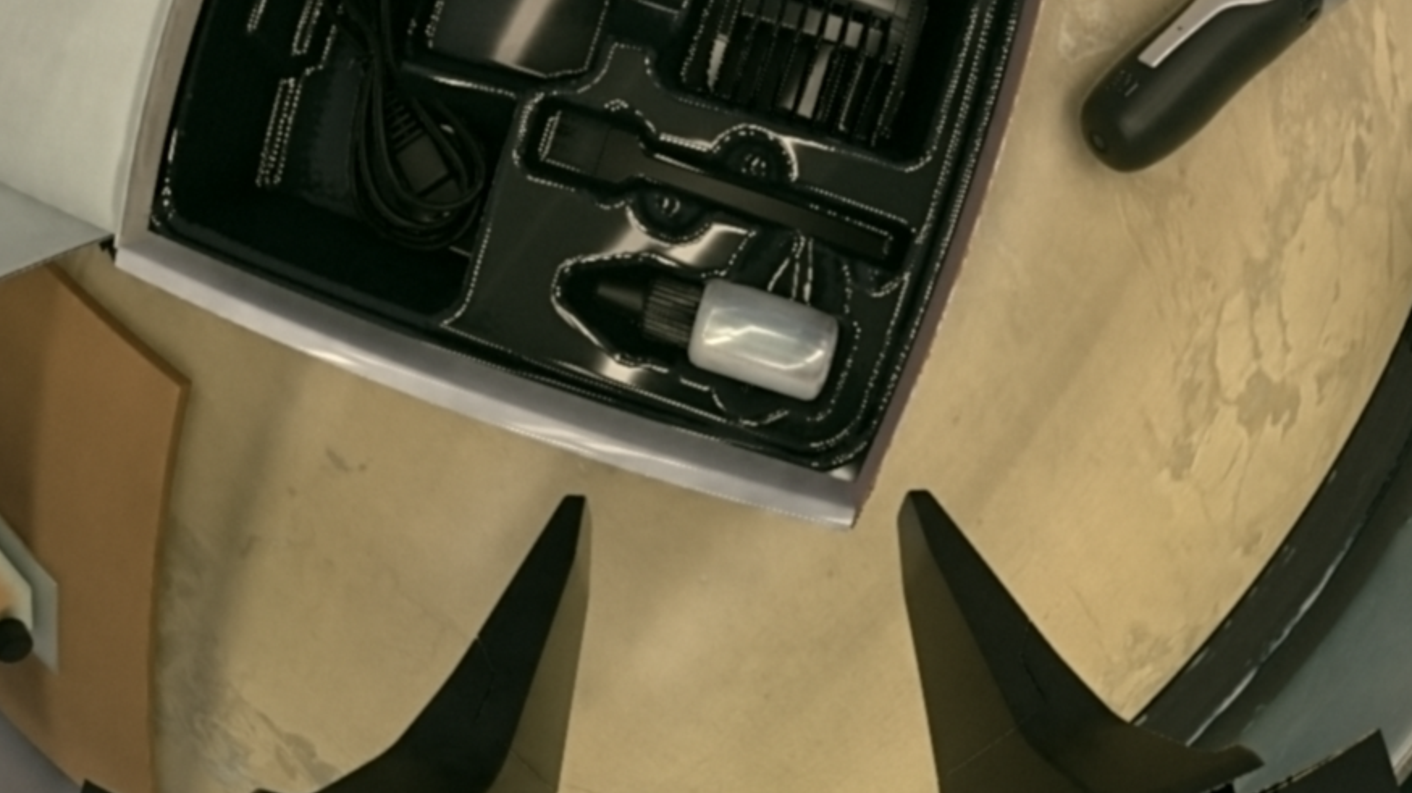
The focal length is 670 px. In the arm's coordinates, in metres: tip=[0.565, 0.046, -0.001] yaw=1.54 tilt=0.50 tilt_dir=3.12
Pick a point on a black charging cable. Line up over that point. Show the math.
Black charging cable: at (424, 189)
Going straight down, the gripper lands at: (728, 383)
Error right in the picture ≈ -0.084 m
Error up in the picture ≈ 0.060 m
Picture right, in the arm's axes = (cos(yaw), sin(yaw)) = (cos(1.54), sin(1.54)) = (0.031, 1.000)
Picture up, in the arm's axes = (-sin(yaw), cos(yaw)) = (-1.000, 0.031)
Move = error right * picture right + error up * picture up = -0.084 * (0.031, 1.000) + 0.060 * (-1.000, 0.031) = (-0.063, -0.082) m
New position = tip + move = (0.565, 0.046) + (-0.063, -0.082) = (0.502, -0.036) m
Distance to move = sqrt((-0.063)^2 + (-0.082)^2) = 0.103 m
Lined up before the move (within 0.02 m)? 0.103 >= 0.02, so no
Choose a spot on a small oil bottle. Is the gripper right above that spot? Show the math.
Small oil bottle: at (795, 351)
Going straight down, the gripper lands at: (728, 383)
Error right in the picture ≈ 0.012 m
Error up in the picture ≈ 0.024 m
Picture right, in the arm's axes = (cos(yaw), sin(yaw)) = (cos(1.54), sin(1.54)) = (0.031, 1.000)
Picture up, in the arm's axes = (-sin(yaw), cos(yaw)) = (-1.000, 0.031)
Move = error right * picture right + error up * picture up = 0.012 * (0.031, 1.000) + 0.024 * (-1.000, 0.031) = (-0.024, 0.013) m
New position = tip + move = (0.565, 0.046) + (-0.024, 0.013) = (0.541, 0.059) m
Distance to move = sqrt((-0.024)^2 + 0.013^2) = 0.027 m
Lined up (within 0.02 m)? 0.027 >= 0.02, so no
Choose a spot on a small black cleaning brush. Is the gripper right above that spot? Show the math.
Small black cleaning brush: at (629, 151)
Going straight down, the gripper lands at: (728, 383)
Error right in the picture ≈ -0.024 m
Error up in the picture ≈ 0.067 m
Picture right, in the arm's axes = (cos(yaw), sin(yaw)) = (cos(1.54), sin(1.54)) = (0.031, 1.000)
Picture up, in the arm's axes = (-sin(yaw), cos(yaw)) = (-1.000, 0.031)
Move = error right * picture right + error up * picture up = -0.024 * (0.031, 1.000) + 0.067 * (-1.000, 0.031) = (-0.068, -0.022) m
New position = tip + move = (0.565, 0.046) + (-0.068, -0.022) = (0.497, 0.024) m
Distance to move = sqrt((-0.068)^2 + (-0.022)^2) = 0.071 m
Lined up (within 0.02 m)? 0.071 >= 0.02, so no
